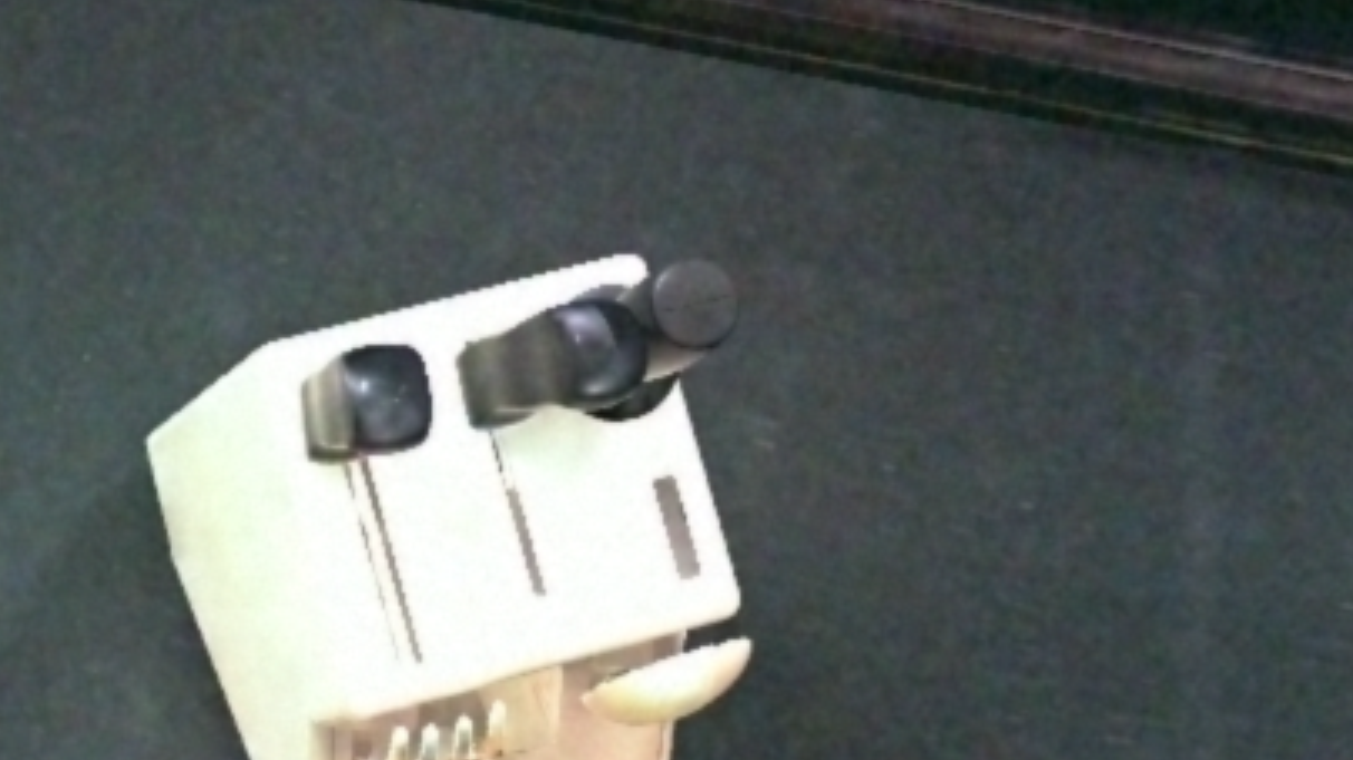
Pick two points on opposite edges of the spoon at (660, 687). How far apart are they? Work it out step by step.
True span ≈ 2.7 cm
Endpoints: (583, 700), (739, 674)
Span in pixels = √((739 - 583)² + (700 - 674)²) = 158 px
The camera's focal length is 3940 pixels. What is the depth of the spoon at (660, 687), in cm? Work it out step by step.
Distance from the camera = focal length · true span / span in pixels = 3940 · 2.7 / 158 = 67.3 cm
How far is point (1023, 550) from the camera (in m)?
0.813
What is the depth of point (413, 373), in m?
0.613
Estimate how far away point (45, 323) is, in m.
0.837
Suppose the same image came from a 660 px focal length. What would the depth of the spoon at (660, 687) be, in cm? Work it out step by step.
Distance from the camera = focal length · true span / span in pixels = 660 · 2.7 / 158 = 11.3 cm
